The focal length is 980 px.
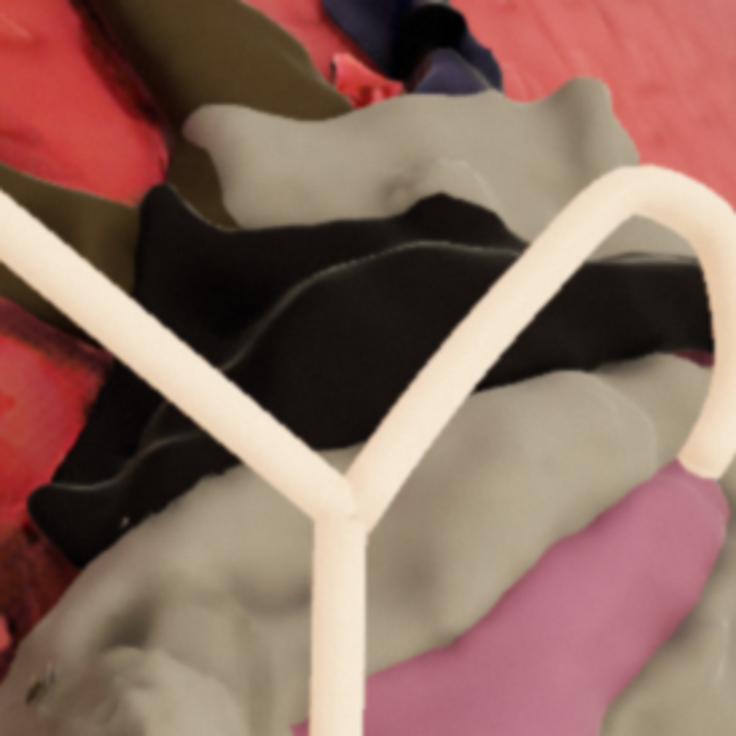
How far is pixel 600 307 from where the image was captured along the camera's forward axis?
0.465 metres

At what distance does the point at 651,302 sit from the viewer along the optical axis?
480mm

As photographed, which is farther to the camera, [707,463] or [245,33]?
[245,33]

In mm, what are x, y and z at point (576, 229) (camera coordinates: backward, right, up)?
(-183, 36, 23)

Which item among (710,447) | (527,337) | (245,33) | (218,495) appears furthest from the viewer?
(245,33)

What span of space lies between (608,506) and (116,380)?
0.214 m

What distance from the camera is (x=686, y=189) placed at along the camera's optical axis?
7.54 inches

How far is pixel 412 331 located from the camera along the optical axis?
40.5 cm

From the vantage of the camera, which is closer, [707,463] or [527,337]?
[707,463]

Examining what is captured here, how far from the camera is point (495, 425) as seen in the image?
0.376 m

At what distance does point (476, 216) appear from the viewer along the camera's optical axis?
497 millimetres

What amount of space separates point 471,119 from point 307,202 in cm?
13.4

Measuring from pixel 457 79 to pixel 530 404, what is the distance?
298mm

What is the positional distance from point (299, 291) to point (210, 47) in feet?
0.626

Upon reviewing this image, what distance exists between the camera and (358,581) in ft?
0.506

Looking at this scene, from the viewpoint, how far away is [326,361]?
381 mm

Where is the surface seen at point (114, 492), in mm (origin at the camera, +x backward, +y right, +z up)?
(-353, -94, -46)

